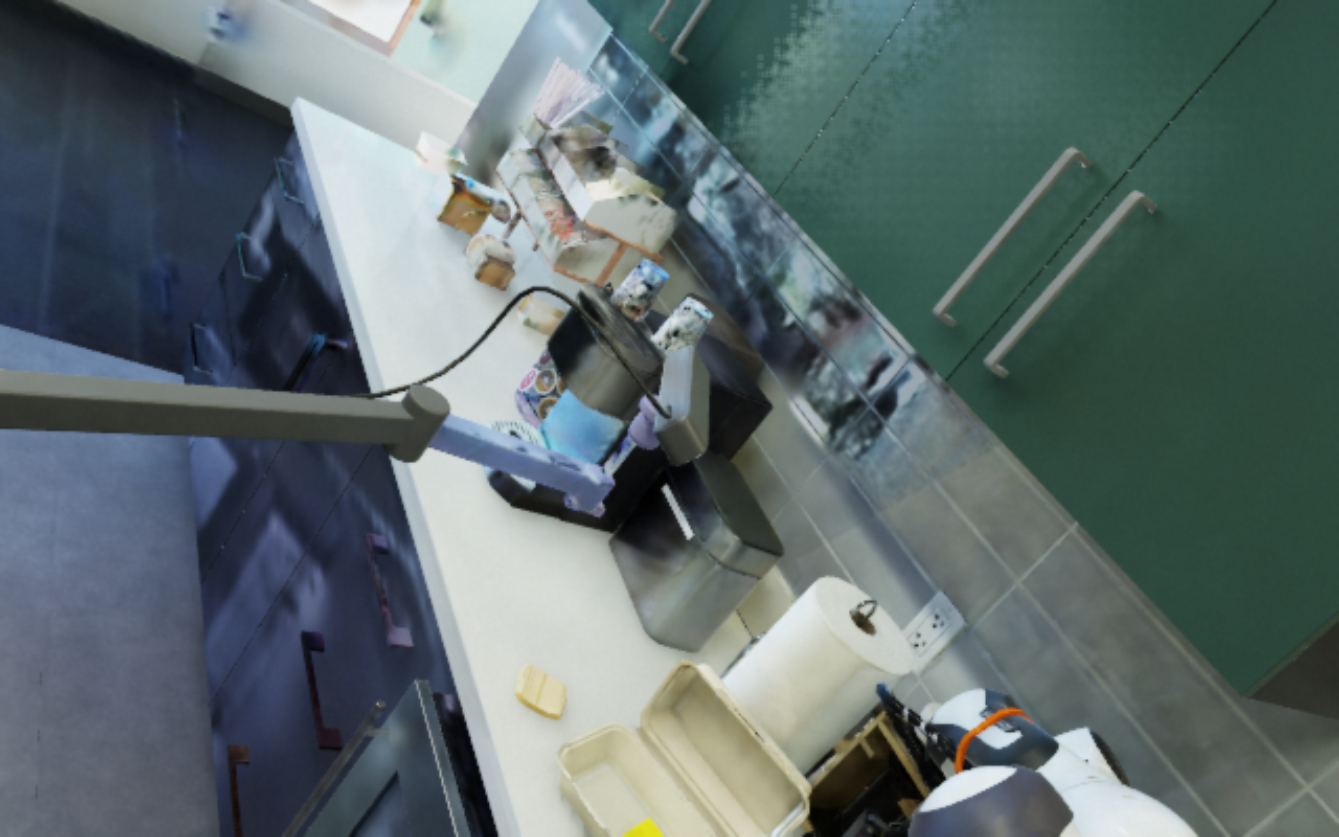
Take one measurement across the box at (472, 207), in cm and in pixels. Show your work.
Actual size: about 18.9 cm
Edge pixels: (433, 190), (508, 223)
Size in the image = sqrt((508 - 433)^2 + (223 - 190)^2) = 82 px
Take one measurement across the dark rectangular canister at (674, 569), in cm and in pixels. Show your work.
Actual size: about 23.9 cm
Edge pixels: (628, 514), (721, 626)
Size in the image = sqrt((721 - 628)^2 + (626 - 514)^2) = 146 px
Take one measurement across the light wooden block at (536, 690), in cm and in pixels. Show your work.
Actual size: about 7.0 cm
Edge pixels: (517, 679), (564, 706)
Size in the image = sqrt((564 - 517)^2 + (706 - 679)^2) = 54 px
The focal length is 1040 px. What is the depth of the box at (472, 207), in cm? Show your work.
Depth = focal length * actual size / size in the image = 1040 * 18.9 / 82 = 239.7 cm
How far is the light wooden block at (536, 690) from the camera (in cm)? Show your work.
Depth = focal length * actual size / size in the image = 1040 * 7.0 / 54 = 134.8 cm
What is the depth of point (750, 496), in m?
1.636
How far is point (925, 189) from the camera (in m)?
1.293
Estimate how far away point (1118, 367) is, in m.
1.041
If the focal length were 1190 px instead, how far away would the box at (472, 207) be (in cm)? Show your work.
Depth = focal length * actual size / size in the image = 1190 * 18.9 / 82 = 274.3 cm
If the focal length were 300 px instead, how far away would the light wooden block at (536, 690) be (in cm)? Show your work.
Depth = focal length * actual size / size in the image = 300 * 7.0 / 54 = 38.9 cm
